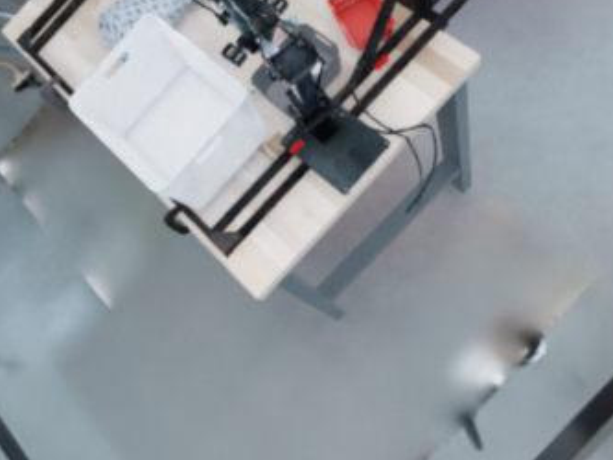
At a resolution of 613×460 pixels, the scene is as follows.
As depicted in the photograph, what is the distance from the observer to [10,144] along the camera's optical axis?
2.798m

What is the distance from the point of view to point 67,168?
8.776ft

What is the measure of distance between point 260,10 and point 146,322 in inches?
63.10

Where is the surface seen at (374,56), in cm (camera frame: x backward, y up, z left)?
(-146.6, 40.8, -15.8)

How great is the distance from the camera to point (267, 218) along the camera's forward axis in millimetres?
1452

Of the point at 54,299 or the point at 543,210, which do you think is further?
the point at 54,299

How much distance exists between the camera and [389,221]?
78.27 inches

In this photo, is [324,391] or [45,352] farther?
[45,352]

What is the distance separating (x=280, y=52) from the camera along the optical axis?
1.072 m

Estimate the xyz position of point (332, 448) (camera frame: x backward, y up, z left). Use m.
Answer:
(-2.090, -0.728, -0.084)

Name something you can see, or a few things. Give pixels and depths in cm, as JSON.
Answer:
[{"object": "large white bin", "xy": [161, 131], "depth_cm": 159.0}]

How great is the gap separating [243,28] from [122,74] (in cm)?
36.6

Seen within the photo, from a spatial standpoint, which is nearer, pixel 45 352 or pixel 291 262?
pixel 291 262

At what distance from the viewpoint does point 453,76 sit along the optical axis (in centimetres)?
142.4

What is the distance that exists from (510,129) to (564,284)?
0.558 m

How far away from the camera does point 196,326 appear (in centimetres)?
232.6

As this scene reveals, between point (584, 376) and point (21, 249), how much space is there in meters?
2.224

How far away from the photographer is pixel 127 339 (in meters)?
2.385
